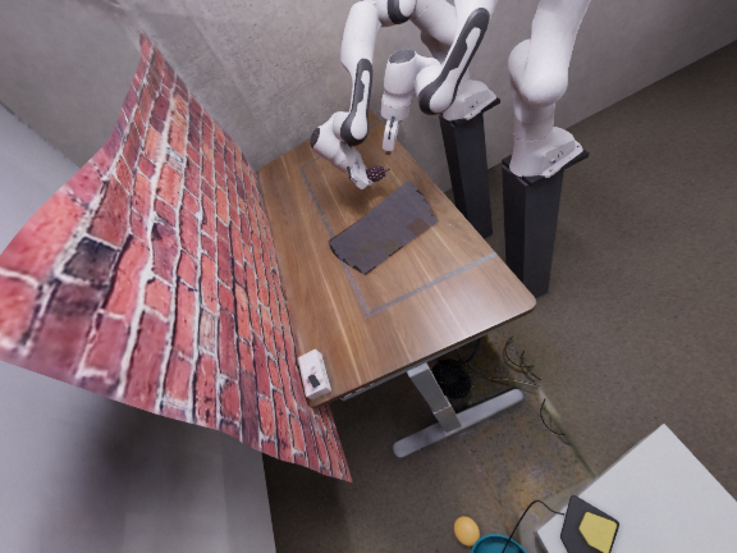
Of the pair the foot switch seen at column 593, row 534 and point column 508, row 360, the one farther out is point column 508, row 360.
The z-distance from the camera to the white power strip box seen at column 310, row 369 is 109 cm.
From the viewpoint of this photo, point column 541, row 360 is 179 cm away.
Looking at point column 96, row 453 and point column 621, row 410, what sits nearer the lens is point column 96, row 453.
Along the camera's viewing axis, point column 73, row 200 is 54 cm out.
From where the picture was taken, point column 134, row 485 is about 112 cm away.
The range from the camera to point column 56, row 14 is 124 cm.
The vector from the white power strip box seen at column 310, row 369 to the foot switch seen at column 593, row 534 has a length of 101 cm.
